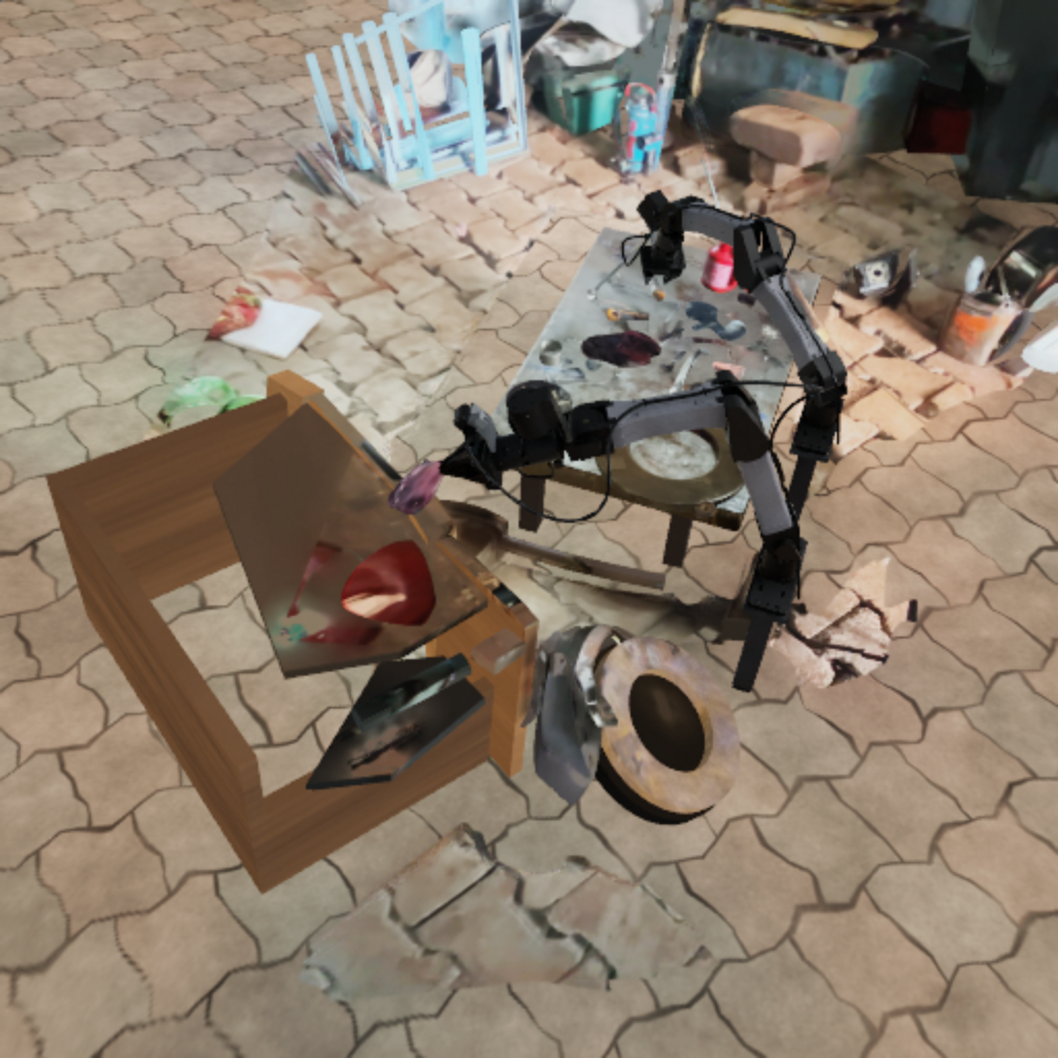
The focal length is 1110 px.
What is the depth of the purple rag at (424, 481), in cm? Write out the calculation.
Physical size ≈ 10.7 cm
Edge pixels: (397, 509), (440, 465)
Size in pixels = √((440 − 397)² + (509 − 465)²) = 62 px
Depth = focal length × physical size ÷ size in pixels = 1110 × 10.7 ÷ 62 = 191.6 cm
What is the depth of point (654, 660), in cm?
210.6
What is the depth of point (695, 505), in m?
2.14
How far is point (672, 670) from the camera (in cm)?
212.1
